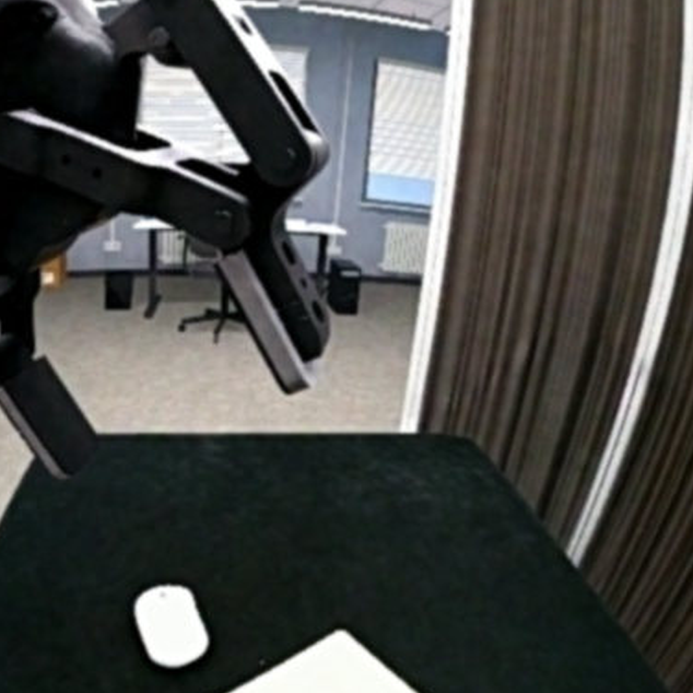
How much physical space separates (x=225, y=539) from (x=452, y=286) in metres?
0.732

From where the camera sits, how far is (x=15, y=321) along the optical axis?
0.151 meters

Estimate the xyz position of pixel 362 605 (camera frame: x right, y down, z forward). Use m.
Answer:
(0.019, 0.267, 0.507)

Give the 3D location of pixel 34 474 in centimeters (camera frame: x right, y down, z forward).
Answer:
(-44.3, 17.1, 65.1)

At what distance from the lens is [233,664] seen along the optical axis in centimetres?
41.3

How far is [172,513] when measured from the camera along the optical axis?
619 mm

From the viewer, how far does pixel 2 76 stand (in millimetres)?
101

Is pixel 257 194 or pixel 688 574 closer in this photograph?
pixel 257 194

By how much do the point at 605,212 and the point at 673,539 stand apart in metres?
0.650

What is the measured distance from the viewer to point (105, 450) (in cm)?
73.9

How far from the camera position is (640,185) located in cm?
90.3

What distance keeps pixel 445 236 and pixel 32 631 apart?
98.8 cm

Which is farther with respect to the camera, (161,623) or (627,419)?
(627,419)

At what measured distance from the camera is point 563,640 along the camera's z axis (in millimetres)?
472

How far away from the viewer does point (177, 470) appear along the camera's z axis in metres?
0.713

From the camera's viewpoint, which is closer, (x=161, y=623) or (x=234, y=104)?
(x=234, y=104)

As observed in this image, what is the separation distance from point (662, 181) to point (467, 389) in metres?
0.611

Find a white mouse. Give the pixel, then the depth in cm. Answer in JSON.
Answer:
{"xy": [179, 625], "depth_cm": 41.2}
